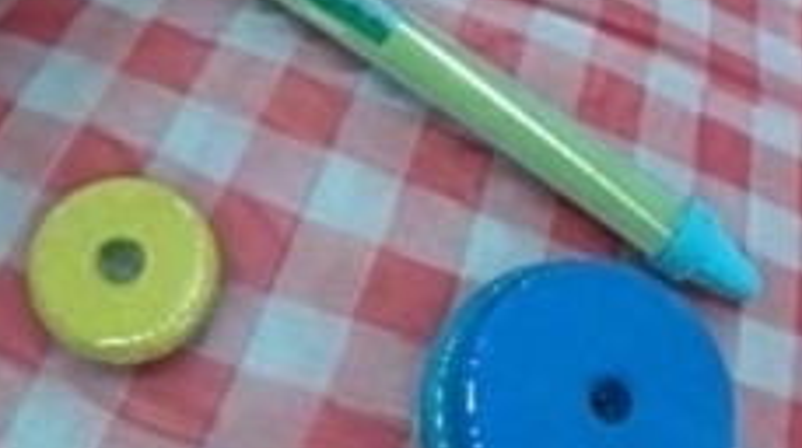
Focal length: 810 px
Question: How broad is the yellow green disc at (152, 239)?
Answer: Roughly 0.065 m.

Question: i need the depth for the yellow green disc at (152, 239)
Answer: Roughly 0.270 m.

Question: How much is the distance from the yellow green disc at (152, 239) to the blue disc at (600, 313)?
Answer: Roughly 0.156 m.

